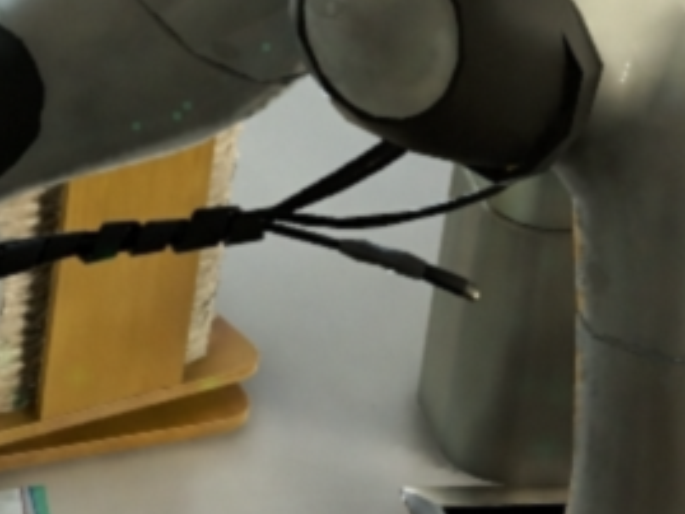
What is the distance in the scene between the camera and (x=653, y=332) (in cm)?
162.7

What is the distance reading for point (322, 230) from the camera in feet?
9.018

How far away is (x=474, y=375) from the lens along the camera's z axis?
250.3 cm

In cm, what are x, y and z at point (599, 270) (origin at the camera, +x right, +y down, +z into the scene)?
(9.3, 0.5, 164.0)

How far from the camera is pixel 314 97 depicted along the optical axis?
2893 millimetres

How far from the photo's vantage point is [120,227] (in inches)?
70.54

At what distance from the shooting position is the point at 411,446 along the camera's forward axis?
2552 millimetres

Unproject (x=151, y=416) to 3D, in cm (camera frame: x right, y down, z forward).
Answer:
(-10.7, 8.9, 252.4)

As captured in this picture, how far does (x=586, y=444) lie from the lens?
5.478 ft

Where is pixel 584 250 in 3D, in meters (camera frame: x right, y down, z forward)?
(0.088, -0.002, 1.653)

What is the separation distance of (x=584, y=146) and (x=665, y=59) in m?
0.043

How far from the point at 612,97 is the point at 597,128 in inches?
0.54

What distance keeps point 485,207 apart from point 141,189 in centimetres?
19.0

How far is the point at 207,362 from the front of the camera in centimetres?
253.9

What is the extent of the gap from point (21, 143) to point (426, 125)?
21.1cm

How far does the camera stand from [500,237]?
96.75 inches
